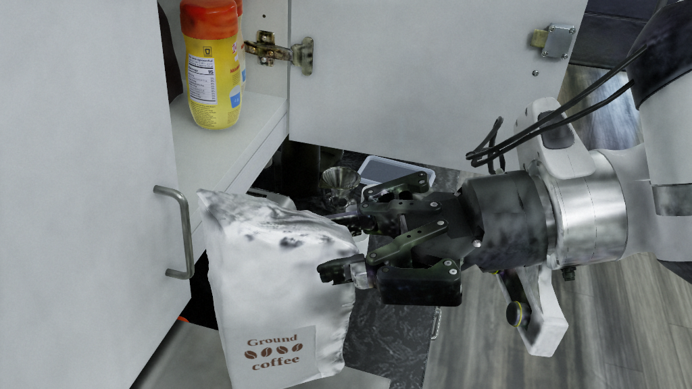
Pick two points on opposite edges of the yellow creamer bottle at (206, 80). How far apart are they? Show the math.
Real size ≈ 7.2 cm
Edge pixels: (186, 82), (240, 78)
Apparent size = √((240 − 186)² + (82 − 78)²) = 54 px
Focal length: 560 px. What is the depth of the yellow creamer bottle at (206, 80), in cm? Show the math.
Depth = focal length × real size ÷ apparent size = 560 × 7.2 ÷ 54 = 74.7 cm
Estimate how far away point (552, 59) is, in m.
0.773
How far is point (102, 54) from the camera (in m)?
0.394
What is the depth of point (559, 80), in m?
0.787
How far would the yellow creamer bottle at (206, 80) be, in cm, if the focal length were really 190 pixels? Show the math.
Depth = focal length × real size ÷ apparent size = 190 × 7.2 ÷ 54 = 25.3 cm
